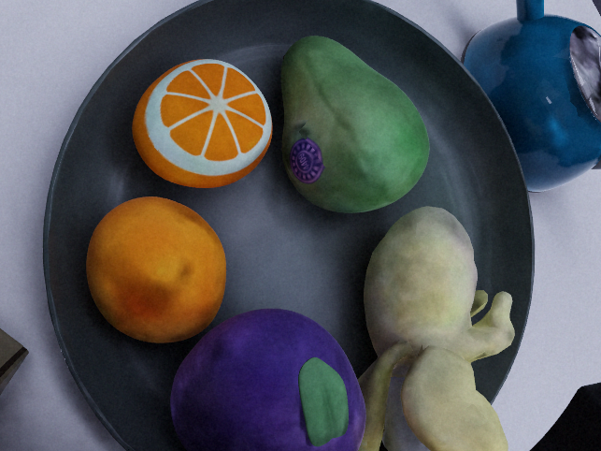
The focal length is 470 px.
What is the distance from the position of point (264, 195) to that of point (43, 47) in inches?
5.13

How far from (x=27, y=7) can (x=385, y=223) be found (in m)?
0.216

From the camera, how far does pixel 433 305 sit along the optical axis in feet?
0.638

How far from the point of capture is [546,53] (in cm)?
24.0

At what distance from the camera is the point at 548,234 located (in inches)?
12.32

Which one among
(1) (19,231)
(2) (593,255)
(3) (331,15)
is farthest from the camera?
(2) (593,255)

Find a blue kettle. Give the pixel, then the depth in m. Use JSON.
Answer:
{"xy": [528, 45], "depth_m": 0.247}

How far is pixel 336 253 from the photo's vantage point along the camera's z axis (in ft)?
0.770

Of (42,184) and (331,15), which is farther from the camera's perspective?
(331,15)

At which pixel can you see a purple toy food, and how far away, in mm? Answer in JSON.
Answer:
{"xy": [293, 435], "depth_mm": 149}

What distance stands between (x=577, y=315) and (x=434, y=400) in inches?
8.72

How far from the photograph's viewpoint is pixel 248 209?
0.716ft

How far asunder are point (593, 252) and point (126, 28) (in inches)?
14.64

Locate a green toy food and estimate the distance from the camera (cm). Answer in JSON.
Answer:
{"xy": [339, 99], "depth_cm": 18.6}

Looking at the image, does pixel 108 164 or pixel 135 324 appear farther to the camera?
pixel 108 164

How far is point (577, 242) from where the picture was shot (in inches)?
12.92

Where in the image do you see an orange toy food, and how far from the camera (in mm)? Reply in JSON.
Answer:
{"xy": [150, 251], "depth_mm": 154}

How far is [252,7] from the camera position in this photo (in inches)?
8.08

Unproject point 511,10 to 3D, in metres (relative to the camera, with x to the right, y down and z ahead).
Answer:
(0.174, -0.167, 0.327)

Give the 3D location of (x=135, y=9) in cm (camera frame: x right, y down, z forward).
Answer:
(-8.1, -10.9, 21.0)

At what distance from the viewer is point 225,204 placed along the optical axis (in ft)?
0.702
